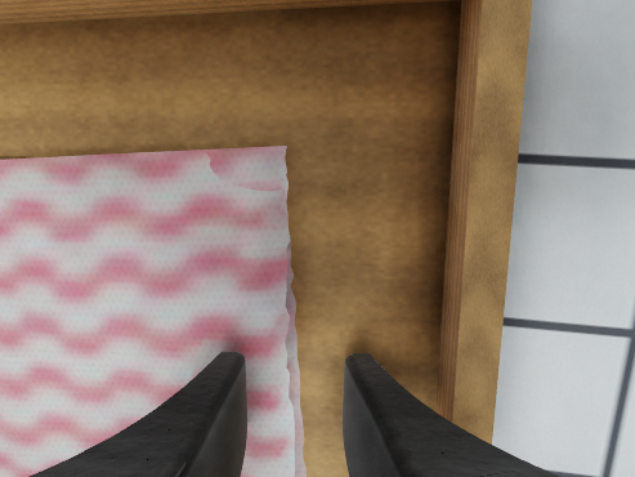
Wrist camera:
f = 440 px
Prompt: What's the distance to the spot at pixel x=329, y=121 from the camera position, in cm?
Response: I'd estimate 10.0 cm.

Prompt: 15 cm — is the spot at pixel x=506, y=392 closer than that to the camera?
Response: yes

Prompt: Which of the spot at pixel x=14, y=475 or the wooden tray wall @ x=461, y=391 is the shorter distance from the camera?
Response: It looks like the wooden tray wall @ x=461, y=391 is nearer.

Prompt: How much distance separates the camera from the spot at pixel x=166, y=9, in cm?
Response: It's roughly 9.6 cm from the lens.

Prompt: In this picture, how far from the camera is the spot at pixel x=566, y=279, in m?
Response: Maybe 0.108 m.

